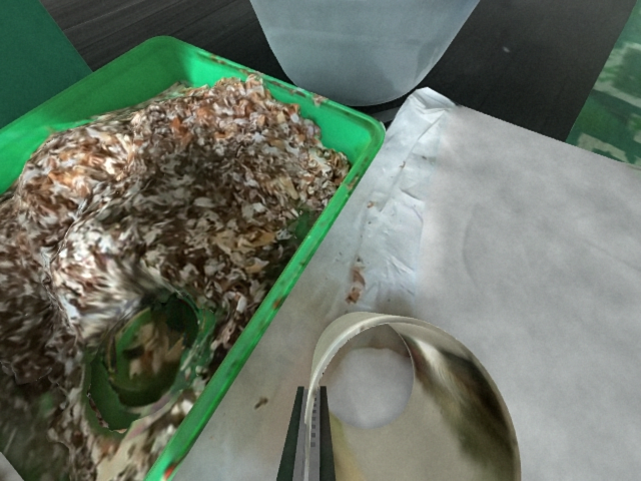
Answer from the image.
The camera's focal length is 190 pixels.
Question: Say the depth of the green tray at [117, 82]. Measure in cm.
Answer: 25.6 cm

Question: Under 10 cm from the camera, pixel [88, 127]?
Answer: no

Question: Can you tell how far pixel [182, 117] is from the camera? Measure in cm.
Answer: 20.1 cm

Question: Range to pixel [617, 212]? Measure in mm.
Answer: 234 mm

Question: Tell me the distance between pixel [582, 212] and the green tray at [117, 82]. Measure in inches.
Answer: 24.8 in

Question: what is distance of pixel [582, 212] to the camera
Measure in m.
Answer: 0.234 m

